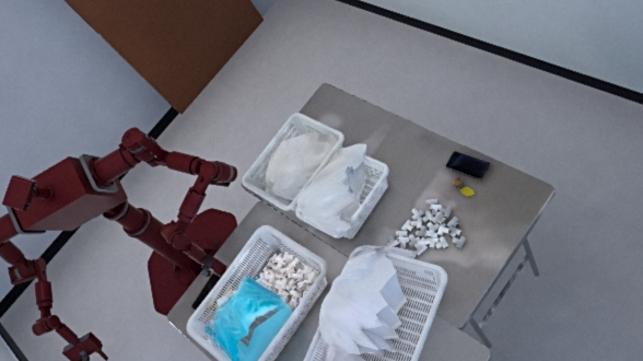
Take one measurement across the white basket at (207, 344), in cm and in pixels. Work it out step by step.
Physical size ≈ 49.5 cm
Edges: (216, 359), (302, 246)
Size in the image = √((302 - 216)² + (359 - 246)²) = 142 px
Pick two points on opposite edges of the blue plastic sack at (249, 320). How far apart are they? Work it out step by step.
Physical size ≈ 26.2 cm
Edges: (224, 351), (274, 292)
Size in the image = √((274 - 224)² + (351 - 292)²) = 77 px
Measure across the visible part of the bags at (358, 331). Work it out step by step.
Physical size ≈ 25.7 cm
Edges: (319, 329), (396, 334)
Size in the image = √((396 - 319)² + (334 - 329)²) = 77 px
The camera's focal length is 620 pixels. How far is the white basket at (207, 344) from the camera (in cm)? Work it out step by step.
Depth = focal length × physical size / size in the image = 620 × 49.5 / 142 = 216.1 cm
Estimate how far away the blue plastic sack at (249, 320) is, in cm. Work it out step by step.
Depth = focal length × physical size / size in the image = 620 × 26.2 / 77 = 211.0 cm
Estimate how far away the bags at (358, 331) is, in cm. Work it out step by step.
Depth = focal length × physical size / size in the image = 620 × 25.7 / 77 = 206.9 cm
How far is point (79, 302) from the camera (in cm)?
376.4
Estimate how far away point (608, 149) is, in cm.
301.0
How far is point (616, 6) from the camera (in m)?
2.631
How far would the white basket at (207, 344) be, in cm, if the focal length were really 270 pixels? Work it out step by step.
Depth = focal length × physical size / size in the image = 270 × 49.5 / 142 = 94.1 cm
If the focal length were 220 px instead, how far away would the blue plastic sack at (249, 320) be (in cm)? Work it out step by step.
Depth = focal length × physical size / size in the image = 220 × 26.2 / 77 = 74.9 cm
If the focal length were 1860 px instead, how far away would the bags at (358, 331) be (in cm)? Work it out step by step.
Depth = focal length × physical size / size in the image = 1860 × 25.7 / 77 = 620.8 cm
